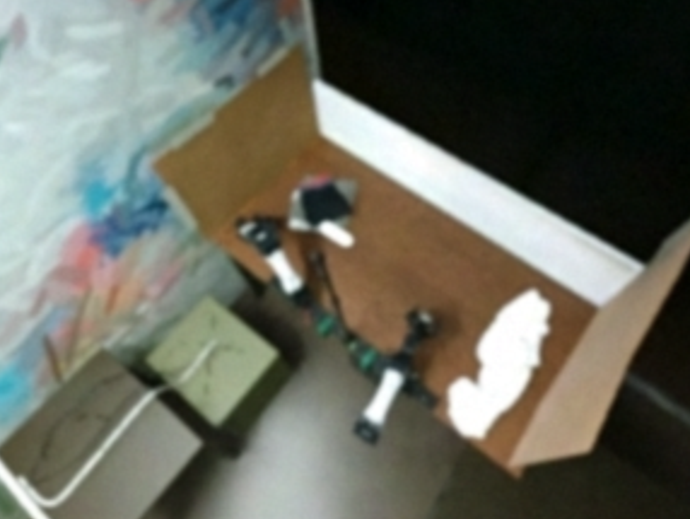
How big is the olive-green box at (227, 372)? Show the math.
True size: about 64.0 cm
Opposite edges: (176, 326), (267, 407)
Size in pixels = sqrt((267 - 176)^2 + (407 - 326)^2) = 122 px
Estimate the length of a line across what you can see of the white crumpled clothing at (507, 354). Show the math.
True size: about 64.8 cm
Opposite edges: (460, 429), (542, 301)
Size in pixels = sqrt((542 - 460)^2 + (429 - 301)^2) = 152 px
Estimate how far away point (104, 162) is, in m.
1.526
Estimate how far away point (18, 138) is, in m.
1.256
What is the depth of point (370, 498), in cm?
231.2
